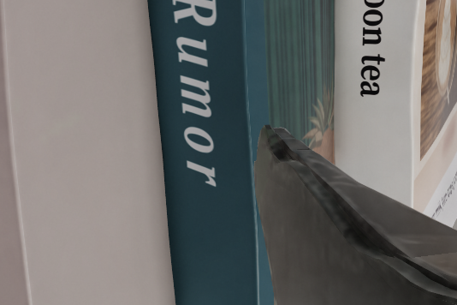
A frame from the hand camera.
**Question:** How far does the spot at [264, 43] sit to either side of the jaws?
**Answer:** 0.057 m to the right.

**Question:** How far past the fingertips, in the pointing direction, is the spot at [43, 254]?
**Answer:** 0.021 m.

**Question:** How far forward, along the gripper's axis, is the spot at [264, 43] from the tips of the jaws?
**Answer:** 0.096 m.

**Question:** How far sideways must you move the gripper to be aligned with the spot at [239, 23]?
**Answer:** 0.045 m to the right.

